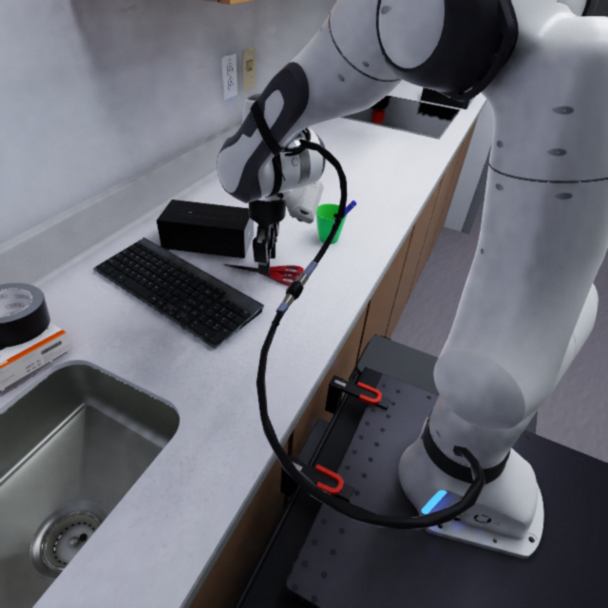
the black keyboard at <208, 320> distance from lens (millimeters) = 828
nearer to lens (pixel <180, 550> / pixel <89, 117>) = pixel <180, 550>
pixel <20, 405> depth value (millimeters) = 709
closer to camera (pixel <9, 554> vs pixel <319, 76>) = pixel <319, 76>
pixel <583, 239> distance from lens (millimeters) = 363
